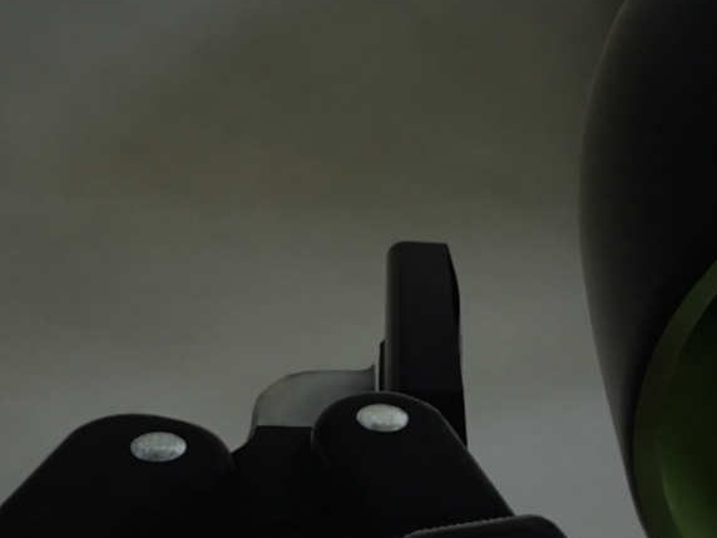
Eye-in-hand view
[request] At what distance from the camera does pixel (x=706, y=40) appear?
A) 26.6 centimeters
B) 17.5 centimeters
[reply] B)
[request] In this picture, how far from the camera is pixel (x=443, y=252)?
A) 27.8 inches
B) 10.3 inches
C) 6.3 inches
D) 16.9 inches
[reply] C)
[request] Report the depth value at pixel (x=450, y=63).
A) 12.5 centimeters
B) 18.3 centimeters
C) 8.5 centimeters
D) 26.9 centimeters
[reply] D)
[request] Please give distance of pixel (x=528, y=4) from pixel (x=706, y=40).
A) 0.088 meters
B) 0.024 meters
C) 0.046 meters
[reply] A)
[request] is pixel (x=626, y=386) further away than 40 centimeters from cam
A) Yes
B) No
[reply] B)
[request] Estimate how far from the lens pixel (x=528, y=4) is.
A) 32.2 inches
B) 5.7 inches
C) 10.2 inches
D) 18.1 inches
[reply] C)
